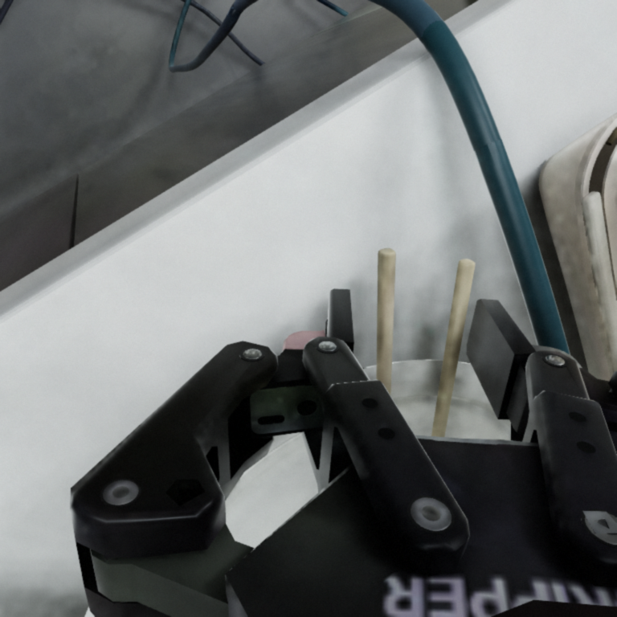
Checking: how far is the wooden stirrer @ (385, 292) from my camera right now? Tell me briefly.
Estimated at 153 mm.

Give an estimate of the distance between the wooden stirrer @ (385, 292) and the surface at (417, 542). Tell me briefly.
Looks like 90 mm.

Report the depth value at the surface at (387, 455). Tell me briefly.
86 mm or so.

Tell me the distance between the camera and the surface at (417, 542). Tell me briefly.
I'd estimate 71 mm.

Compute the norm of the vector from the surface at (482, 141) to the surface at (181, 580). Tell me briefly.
roughly 141 mm

